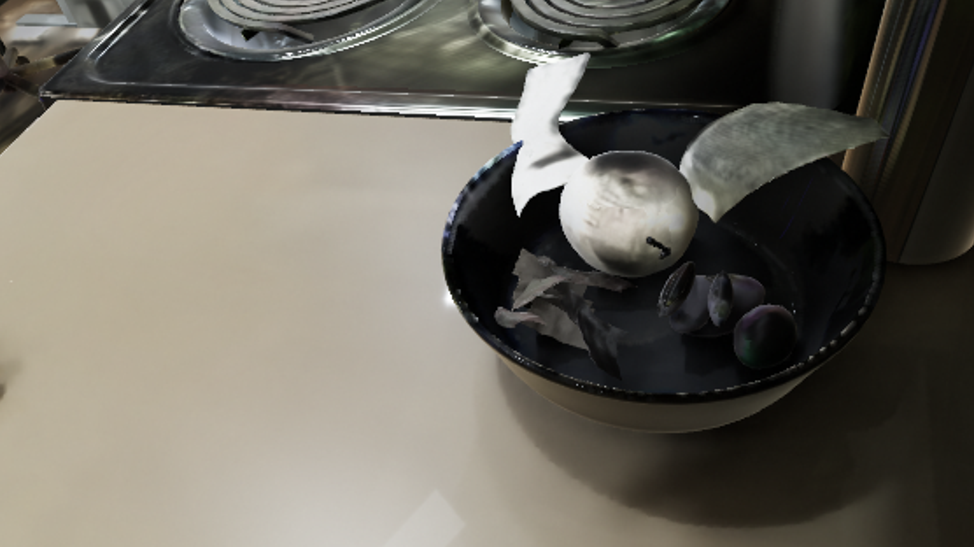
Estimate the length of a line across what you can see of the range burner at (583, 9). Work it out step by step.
Actual size ~ 12.1 cm
Edge pixels: (513, 9), (691, 9)
Apparent size = 691 - 513 = 178 px
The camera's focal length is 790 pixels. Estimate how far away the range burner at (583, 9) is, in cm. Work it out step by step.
Distance = focal length * actual size / apparent size = 790 * 12.1 / 178 = 53.7 cm
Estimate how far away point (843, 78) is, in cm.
43.2
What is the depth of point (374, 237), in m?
0.438
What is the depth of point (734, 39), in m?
0.515
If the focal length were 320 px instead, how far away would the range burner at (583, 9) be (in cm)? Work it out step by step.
Distance = focal length * actual size / apparent size = 320 * 12.1 / 178 = 21.8 cm
